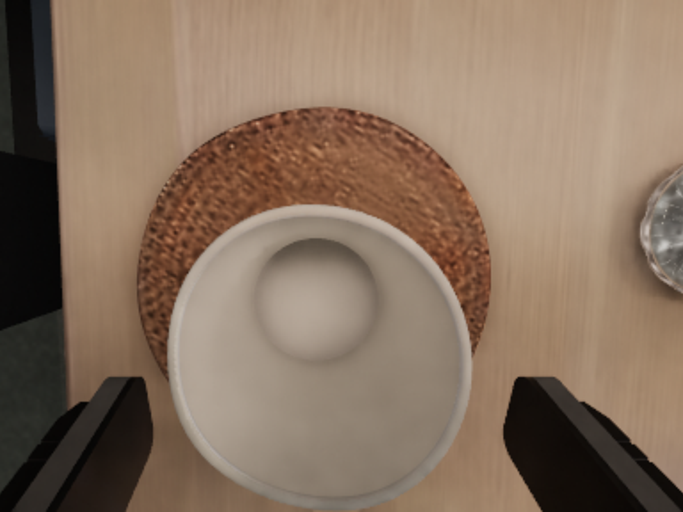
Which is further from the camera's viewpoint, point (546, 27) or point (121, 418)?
point (546, 27)

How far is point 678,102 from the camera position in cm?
18.3

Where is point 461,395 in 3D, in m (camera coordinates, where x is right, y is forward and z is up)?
(0.027, 0.094, -0.032)

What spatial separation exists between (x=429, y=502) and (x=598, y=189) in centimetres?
16.2

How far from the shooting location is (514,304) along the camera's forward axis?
0.608 ft

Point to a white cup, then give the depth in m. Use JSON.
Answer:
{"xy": [342, 372], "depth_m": 0.154}

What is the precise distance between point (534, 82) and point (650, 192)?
70 millimetres

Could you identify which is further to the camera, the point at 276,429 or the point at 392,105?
the point at 392,105

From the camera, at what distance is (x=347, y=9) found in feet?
0.549

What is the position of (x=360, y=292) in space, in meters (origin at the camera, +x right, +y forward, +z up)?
(0.007, 0.166, -0.015)

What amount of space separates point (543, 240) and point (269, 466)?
5.86 inches

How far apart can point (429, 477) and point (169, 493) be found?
0.407 feet

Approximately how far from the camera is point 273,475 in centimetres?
9.8

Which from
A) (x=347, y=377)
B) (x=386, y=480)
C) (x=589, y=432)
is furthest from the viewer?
(x=347, y=377)

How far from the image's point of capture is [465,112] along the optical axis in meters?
0.175

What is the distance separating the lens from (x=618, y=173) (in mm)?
184

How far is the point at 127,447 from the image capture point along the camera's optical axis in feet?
0.251

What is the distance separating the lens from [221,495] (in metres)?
0.182
